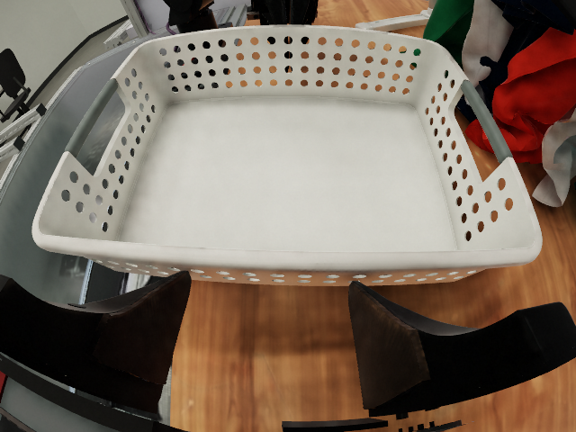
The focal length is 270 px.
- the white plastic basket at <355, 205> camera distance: 20.3 centimetres
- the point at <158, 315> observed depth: 10.3 centimetres
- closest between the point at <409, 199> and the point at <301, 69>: the point at <409, 199>
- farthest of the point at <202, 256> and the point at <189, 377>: the point at <189, 377>
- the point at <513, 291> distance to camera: 16.5 centimetres
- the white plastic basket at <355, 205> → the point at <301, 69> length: 24.1 centimetres
